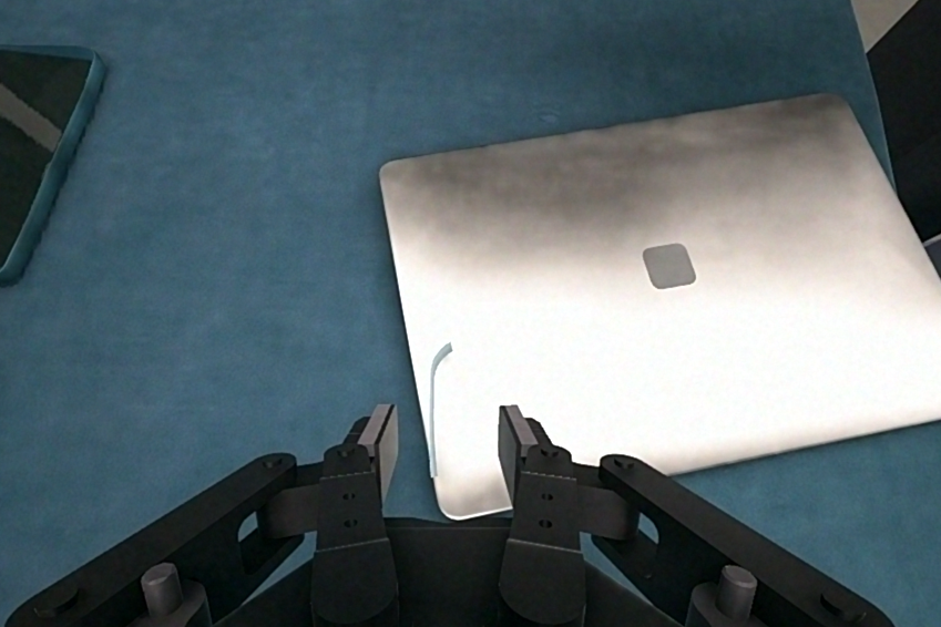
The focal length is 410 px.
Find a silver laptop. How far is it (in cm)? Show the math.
Pixel: (584, 309)
Edge pixels: (409, 343), (919, 241)
Span in pixels = √((919 - 409)² + (343 - 241)²) = 520 px
Actual span ≈ 30.2 cm
Distance from the camera = focal length × actual span / span in pixels = 410 × 30.2 / 520 = 23.8 cm
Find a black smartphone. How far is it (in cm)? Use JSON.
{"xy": [18, 178], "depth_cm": 24.9}
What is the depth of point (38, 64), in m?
0.272
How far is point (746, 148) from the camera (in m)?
0.249
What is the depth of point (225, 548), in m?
0.086
